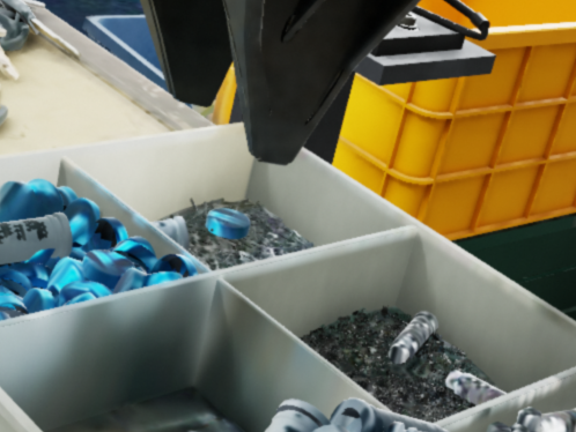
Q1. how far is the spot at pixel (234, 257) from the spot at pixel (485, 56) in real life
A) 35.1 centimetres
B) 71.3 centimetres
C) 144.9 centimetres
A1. A

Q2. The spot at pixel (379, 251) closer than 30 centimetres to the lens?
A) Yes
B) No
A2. B

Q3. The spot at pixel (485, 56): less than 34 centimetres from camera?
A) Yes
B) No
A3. B

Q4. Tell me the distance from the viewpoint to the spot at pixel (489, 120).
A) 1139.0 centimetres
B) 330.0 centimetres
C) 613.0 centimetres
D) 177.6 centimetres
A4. D

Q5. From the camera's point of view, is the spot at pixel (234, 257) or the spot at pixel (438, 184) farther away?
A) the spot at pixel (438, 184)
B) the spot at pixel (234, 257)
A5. A

